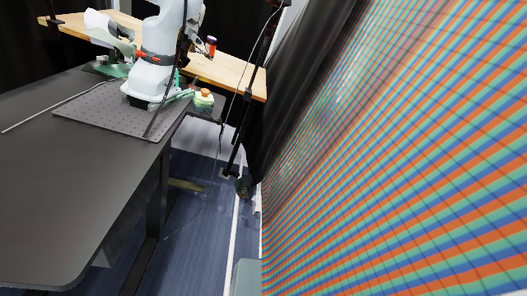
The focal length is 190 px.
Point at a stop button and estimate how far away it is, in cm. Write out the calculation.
Position in the image: (205, 100)
Endpoints: (201, 112), (204, 88)
Size in pixels = √((204 - 201)² + (112 - 88)²) = 24 px
Real size ≈ 10.8 cm
Depth = focal length · real size / size in pixels = 190 · 10.8 / 24 = 85.5 cm
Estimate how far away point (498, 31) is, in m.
0.389
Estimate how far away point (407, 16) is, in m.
0.628
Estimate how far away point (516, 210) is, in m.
0.306
